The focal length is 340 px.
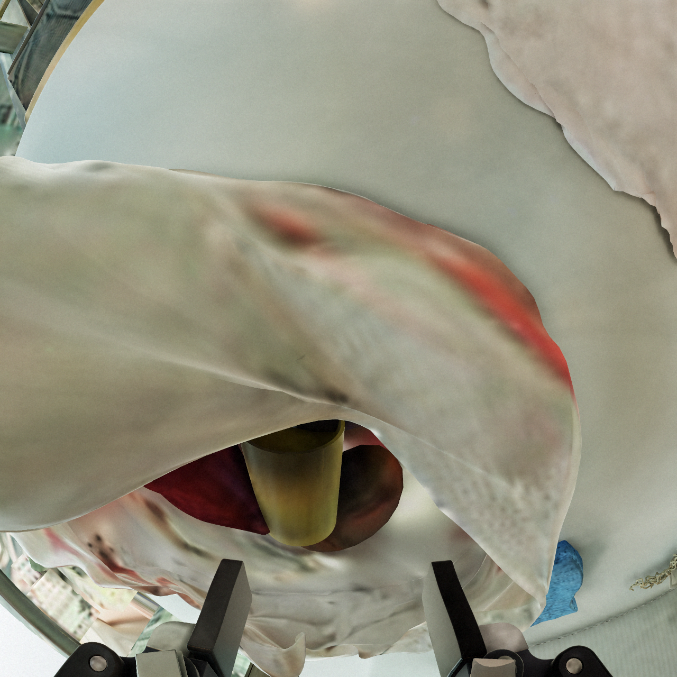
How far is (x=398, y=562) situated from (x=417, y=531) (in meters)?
0.038

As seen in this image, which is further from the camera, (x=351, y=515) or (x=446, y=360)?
(x=351, y=515)

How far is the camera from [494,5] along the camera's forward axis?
0.238 ft

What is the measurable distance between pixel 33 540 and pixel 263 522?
0.422 feet

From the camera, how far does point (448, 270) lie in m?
0.100

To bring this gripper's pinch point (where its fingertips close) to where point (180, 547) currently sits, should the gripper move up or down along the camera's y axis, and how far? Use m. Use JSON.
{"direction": "down", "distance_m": 0.117}

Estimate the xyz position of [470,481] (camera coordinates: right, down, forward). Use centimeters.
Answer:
(4.1, 4.5, 9.3)

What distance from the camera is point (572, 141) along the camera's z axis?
0.300 ft

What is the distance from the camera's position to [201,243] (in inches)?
3.52

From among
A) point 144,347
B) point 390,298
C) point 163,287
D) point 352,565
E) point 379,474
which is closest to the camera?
point 144,347

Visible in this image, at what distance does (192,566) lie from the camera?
25.8 cm

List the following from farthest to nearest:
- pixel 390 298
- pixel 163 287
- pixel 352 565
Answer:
1. pixel 352 565
2. pixel 390 298
3. pixel 163 287

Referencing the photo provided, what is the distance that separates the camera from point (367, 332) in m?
0.091

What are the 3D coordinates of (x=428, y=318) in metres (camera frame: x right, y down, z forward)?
(0.025, -0.006, 0.089)

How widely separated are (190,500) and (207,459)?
0.021m

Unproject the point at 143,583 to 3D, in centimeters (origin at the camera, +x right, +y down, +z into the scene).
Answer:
(-14.3, 18.0, 17.0)

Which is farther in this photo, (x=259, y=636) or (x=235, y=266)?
(x=259, y=636)

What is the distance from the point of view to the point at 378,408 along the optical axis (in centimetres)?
9.5

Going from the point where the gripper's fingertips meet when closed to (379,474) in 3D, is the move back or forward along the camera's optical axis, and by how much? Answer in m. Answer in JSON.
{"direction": "forward", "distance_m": 0.055}

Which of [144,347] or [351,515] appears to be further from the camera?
[351,515]

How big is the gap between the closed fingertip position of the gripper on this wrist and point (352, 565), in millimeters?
134

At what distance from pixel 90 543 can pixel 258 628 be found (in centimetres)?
15.0

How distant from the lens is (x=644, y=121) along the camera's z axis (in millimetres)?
68

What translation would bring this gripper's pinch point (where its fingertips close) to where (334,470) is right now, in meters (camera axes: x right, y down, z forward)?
(-0.001, -0.023, 0.038)

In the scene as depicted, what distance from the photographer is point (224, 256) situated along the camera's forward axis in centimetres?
9.3

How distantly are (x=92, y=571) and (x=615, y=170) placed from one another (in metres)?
0.303

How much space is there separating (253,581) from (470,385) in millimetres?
279
